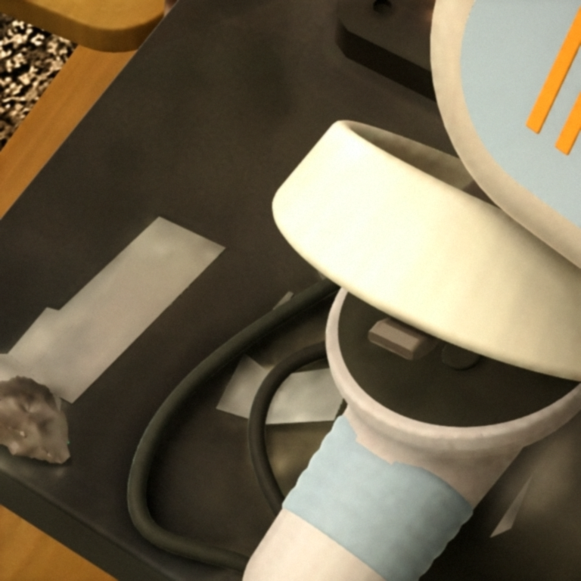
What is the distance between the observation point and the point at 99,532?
22.67 inches

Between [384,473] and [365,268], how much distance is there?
69 mm

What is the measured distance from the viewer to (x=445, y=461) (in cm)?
50.8

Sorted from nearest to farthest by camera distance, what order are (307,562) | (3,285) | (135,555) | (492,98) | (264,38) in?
1. (492,98)
2. (307,562)
3. (135,555)
4. (3,285)
5. (264,38)

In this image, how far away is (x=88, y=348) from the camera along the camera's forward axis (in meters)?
0.601

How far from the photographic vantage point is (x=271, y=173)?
0.631 meters

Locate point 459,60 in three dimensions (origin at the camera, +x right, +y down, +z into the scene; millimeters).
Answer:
(31, -43, 427)

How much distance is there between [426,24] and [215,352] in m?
0.118

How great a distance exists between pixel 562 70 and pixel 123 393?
21.6cm

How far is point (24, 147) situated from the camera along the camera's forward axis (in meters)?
1.593

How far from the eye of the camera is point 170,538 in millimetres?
569

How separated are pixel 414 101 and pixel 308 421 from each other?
4.29 inches

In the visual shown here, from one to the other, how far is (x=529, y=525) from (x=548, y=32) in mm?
190

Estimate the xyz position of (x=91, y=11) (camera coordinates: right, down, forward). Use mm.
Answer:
(-73, -102, 843)

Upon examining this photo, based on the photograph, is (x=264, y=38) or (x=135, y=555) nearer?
(x=135, y=555)

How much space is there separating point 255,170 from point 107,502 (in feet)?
0.352

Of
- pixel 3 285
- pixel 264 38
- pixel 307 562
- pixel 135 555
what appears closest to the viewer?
pixel 307 562

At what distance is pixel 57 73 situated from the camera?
1.657 metres

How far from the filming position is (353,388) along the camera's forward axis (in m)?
0.509

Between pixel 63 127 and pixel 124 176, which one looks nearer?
pixel 124 176

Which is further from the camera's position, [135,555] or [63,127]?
[63,127]

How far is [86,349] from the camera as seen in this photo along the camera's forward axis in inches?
23.68

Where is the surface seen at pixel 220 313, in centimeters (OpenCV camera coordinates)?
(-1.8, 0.6, 60.8)
